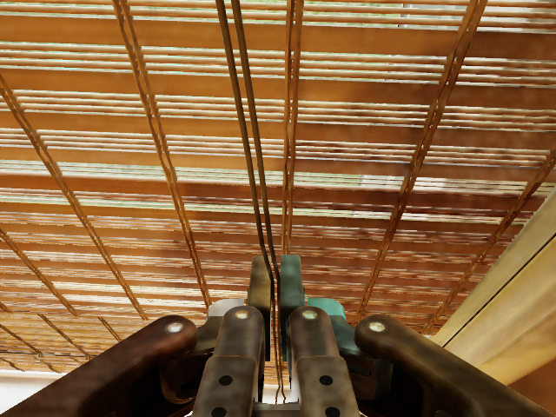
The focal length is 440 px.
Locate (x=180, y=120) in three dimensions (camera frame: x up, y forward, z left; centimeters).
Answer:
(3.3, 16.1, 3.6)

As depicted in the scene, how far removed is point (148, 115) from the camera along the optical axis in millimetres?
159

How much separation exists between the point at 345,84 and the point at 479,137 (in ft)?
0.183

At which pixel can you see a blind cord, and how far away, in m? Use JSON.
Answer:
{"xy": [248, 89], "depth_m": 0.083}

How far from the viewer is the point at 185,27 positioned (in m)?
0.131

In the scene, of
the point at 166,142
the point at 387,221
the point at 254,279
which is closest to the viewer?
the point at 254,279

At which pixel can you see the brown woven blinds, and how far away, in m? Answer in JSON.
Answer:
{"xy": [391, 264], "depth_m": 0.237}

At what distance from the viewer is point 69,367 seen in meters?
0.573

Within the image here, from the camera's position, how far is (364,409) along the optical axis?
124mm

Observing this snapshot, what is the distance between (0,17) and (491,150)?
17.2cm

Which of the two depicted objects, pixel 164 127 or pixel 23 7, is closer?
pixel 23 7

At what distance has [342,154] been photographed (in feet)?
0.565

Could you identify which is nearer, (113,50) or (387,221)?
(113,50)

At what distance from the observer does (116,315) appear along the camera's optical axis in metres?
0.319

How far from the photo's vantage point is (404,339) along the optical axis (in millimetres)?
116

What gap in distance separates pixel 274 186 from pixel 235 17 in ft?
0.389

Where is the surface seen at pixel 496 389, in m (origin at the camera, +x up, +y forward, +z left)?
(-0.041, 0.100, -0.050)

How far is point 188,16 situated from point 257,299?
8.8cm

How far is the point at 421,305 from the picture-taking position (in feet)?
0.905
